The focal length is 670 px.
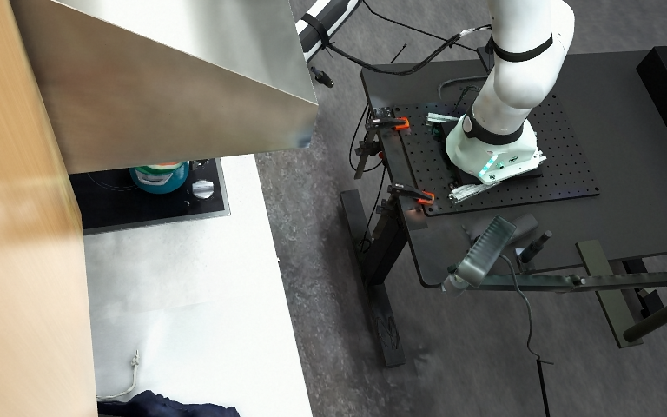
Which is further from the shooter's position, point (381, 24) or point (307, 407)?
point (381, 24)

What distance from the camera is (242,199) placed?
129.0cm

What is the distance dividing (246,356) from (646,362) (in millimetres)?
1654

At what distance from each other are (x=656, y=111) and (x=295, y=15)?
59.36 inches

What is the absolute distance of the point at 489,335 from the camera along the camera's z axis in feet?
7.212

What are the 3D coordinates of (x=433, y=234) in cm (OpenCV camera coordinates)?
(22.2, 5.7, 147.5)

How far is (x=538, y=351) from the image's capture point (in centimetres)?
220.0

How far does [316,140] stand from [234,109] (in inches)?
73.49

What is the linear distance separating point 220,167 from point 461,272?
62.7 cm

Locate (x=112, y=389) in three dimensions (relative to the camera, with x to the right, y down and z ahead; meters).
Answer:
(-0.358, 0.293, 1.081)

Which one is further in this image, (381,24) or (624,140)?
(381,24)

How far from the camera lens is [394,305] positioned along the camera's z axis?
2.195 meters

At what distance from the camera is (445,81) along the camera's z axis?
1691 mm

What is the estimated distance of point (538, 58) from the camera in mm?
1172

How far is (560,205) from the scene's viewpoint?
1573 mm

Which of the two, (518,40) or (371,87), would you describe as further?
(371,87)

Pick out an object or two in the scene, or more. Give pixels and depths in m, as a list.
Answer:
- teal pot [156,181]: 1.205 m

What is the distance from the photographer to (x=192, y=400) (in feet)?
3.587
